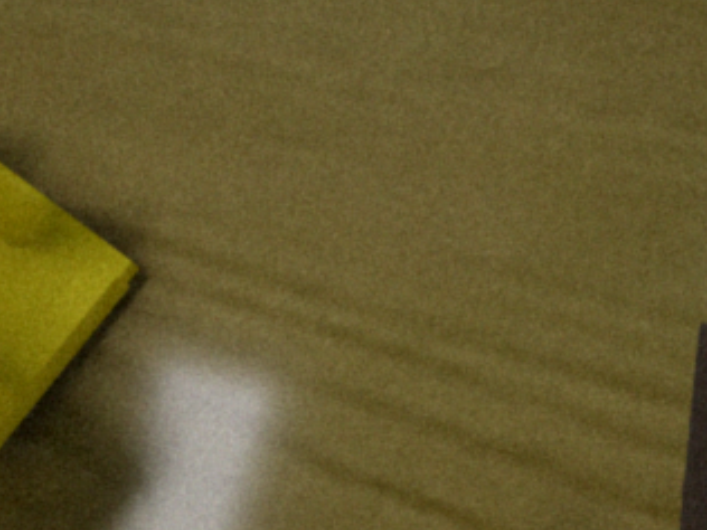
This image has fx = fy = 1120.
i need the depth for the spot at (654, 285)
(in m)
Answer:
0.219 meters
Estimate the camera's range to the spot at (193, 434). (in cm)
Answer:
22.3 centimeters
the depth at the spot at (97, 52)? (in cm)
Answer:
25.1 centimeters
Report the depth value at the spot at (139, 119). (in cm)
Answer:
24.4 centimeters
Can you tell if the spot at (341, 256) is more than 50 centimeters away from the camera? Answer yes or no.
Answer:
no
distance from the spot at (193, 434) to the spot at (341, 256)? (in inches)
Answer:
1.8 inches
